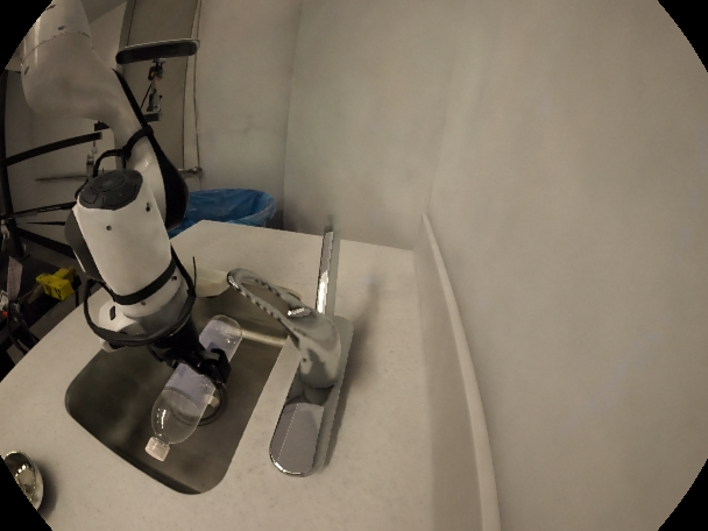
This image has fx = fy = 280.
Measured from the camera, the closer of pixel (x=169, y=339) and the water bottle @ (x=185, y=398) is pixel (x=169, y=339).
From the lens, the power splitter @ (x=47, y=282) is about 30.2 centimetres away.
The tap lever @ (x=310, y=321) has a depth from the camera of 26.6 centimetres.
By my estimate, pixel (x=388, y=494) is 20.3 centimetres from the camera.
